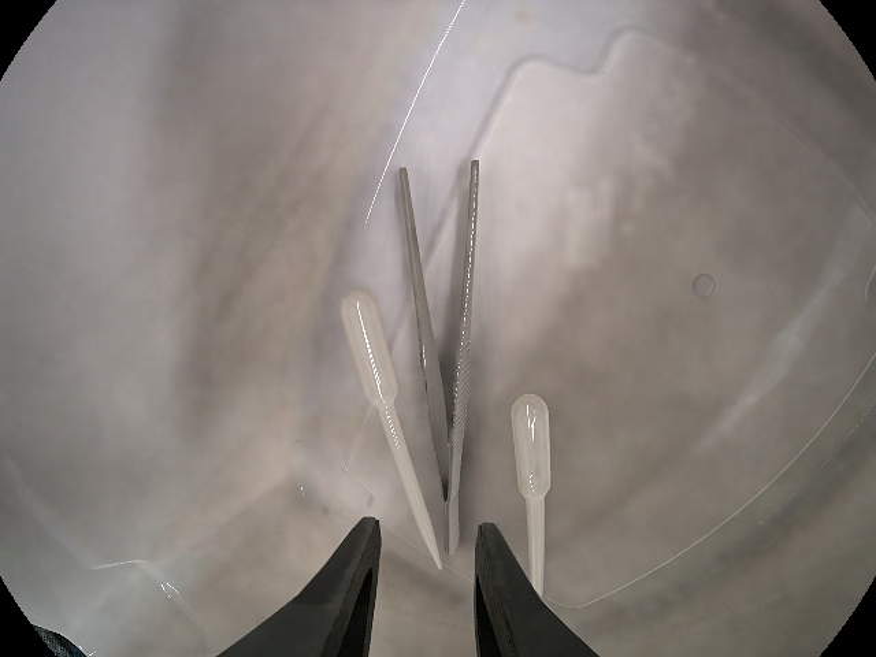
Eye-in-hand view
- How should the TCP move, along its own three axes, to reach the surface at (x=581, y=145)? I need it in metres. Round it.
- In the gripper frame, the offset from the fingertips to the surface at (x=581, y=145) is 0.04 meters to the right, 0.10 meters up and 0.02 meters forward.
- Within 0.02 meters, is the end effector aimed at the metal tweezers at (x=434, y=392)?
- No
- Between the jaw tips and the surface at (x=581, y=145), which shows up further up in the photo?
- The surface at (x=581, y=145) is further up in the photo.
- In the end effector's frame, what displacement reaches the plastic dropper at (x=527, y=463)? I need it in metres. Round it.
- 0.03 meters to the right, 0.02 meters up and 0.01 meters forward in the gripper frame.
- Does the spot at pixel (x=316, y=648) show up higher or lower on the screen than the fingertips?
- The spot at pixel (x=316, y=648) is lower in the picture.
